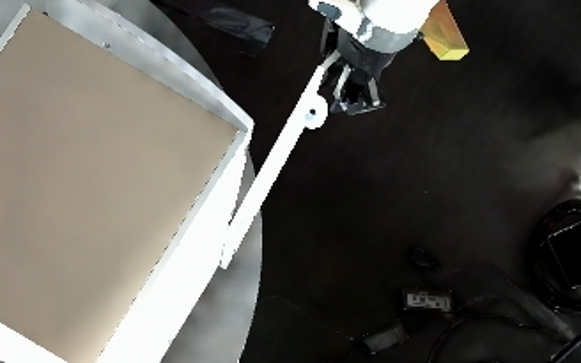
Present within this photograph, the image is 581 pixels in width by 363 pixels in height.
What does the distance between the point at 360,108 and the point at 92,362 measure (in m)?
0.55

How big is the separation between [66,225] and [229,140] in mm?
177

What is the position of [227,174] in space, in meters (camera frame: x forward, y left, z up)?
(1.497, 0.063, 0.007)

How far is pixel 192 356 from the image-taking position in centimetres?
222.9

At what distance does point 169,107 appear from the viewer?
145.9 centimetres

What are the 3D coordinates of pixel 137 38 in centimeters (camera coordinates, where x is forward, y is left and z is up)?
(141.9, 14.6, 13.7)

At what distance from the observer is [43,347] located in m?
1.40

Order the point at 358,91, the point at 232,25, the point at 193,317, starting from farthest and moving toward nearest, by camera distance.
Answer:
1. the point at 232,25
2. the point at 193,317
3. the point at 358,91

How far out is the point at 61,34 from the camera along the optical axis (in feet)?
4.81

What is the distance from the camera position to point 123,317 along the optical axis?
4.623ft

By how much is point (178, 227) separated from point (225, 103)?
0.13 m

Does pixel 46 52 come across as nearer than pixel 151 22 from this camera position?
Yes

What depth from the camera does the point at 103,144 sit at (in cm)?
144.5

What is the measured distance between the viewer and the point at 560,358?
2638 millimetres

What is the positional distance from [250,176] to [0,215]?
90.4 cm

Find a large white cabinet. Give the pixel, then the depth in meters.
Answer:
(110, 181), 1.437 meters

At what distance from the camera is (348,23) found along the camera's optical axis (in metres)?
1.71

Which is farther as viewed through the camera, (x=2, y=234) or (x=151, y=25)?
(x=151, y=25)
